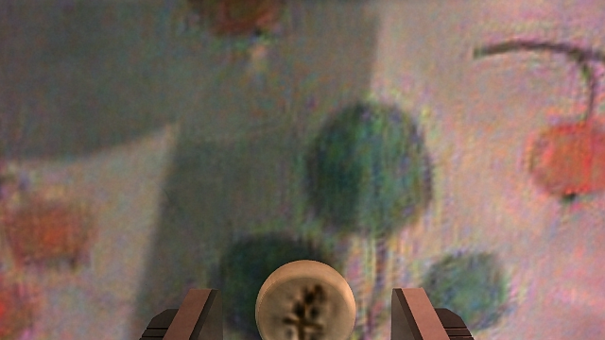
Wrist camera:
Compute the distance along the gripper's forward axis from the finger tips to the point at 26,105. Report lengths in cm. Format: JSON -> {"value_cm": 1.7}
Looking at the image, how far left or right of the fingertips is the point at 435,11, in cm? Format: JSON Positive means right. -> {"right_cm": 3.0}
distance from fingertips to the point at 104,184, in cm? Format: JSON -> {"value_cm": 6.2}
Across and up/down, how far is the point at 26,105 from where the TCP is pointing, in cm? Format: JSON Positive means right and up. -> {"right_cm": -6.8, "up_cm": 5.2}
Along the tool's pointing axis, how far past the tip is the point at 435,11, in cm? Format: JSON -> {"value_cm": 1.7}
